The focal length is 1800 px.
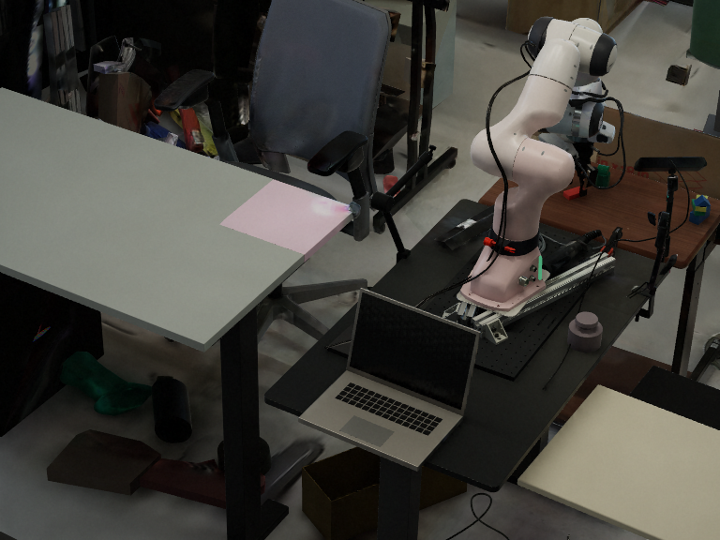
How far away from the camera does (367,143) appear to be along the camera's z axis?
517.9 centimetres

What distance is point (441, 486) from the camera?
4980 mm

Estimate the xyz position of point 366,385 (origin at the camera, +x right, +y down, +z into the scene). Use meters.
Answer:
(0.014, 0.266, 4.133)

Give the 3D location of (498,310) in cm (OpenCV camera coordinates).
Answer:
(33.1, 9.8, 431.5)

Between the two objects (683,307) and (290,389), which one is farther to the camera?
(683,307)

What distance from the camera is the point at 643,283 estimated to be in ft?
14.63

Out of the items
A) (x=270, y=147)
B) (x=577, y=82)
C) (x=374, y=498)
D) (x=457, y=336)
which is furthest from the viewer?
(x=270, y=147)

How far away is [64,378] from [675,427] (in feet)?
6.52

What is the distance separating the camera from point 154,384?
5.29 m

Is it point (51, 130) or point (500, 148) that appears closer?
point (500, 148)

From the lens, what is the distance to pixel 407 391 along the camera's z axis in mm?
4109

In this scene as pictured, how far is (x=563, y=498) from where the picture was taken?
3974 mm

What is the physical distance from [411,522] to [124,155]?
4.507 ft

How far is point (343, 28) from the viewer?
5.19 m

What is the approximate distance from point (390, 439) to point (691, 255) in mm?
1166

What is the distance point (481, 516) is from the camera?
15.553ft

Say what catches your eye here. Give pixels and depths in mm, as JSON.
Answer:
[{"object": "long black slab", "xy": [475, 222], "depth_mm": 4698}, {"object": "laptop", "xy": [412, 419], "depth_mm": 4035}, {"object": "stop switch", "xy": [583, 323], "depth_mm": 4252}, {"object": "black hollow cylinder", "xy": [177, 424], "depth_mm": 5257}]

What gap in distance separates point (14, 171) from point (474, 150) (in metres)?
1.34
